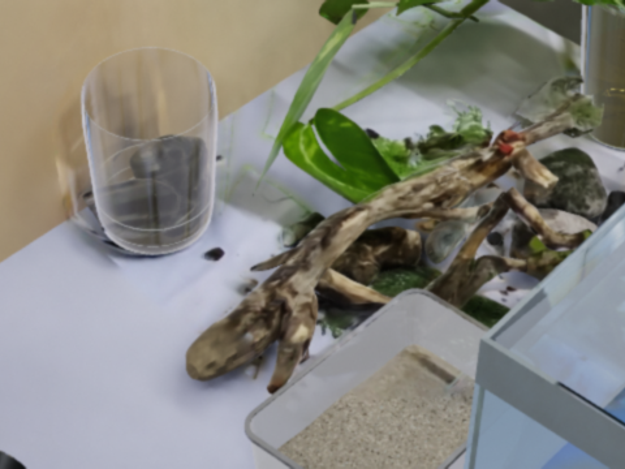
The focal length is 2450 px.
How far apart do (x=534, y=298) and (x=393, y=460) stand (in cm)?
20.1

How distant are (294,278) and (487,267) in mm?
142

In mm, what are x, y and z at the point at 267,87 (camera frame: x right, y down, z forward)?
(-37, -121, 2023)

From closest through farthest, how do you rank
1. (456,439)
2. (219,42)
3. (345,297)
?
(456,439) → (345,297) → (219,42)

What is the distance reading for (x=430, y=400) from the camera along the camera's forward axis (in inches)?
68.45

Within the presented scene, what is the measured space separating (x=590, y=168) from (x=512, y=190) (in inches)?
6.54

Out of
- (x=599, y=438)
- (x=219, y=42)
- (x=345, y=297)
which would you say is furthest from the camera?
(x=219, y=42)

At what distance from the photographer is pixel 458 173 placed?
1.861 m

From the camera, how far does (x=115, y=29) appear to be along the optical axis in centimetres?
186.4

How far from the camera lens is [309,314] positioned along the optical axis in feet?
5.867

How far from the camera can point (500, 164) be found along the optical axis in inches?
74.14

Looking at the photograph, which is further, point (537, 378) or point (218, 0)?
point (218, 0)

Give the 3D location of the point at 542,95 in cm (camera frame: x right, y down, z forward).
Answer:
(18.3, -11.1, 195.6)

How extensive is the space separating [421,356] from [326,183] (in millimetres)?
180

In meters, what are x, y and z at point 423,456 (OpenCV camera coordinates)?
(0.077, 0.154, 1.702)

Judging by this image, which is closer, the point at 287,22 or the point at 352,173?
the point at 352,173

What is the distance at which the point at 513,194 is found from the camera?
1768 mm

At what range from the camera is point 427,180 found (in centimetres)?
183.5

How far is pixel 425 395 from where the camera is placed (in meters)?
1.742

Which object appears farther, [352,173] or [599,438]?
[352,173]

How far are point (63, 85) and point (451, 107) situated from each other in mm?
332

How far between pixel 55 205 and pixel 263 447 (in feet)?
1.152

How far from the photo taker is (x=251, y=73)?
2.001m
